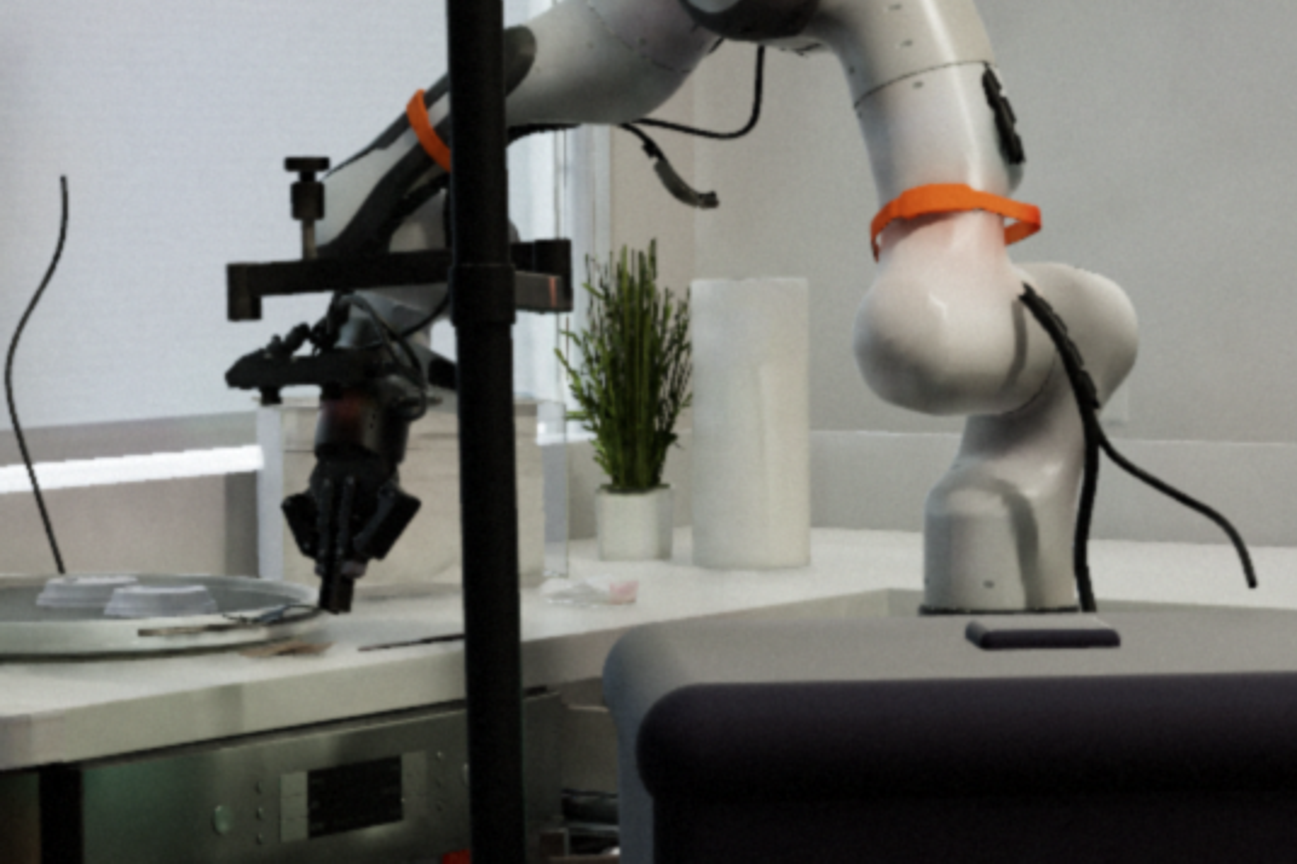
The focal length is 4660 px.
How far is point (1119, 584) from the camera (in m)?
4.270
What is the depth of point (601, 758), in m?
3.876
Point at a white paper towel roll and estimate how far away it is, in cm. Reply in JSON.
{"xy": [763, 340], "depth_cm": 443.2}
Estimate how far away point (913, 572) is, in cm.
441.9
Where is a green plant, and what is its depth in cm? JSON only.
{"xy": [640, 502], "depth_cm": 456.6}
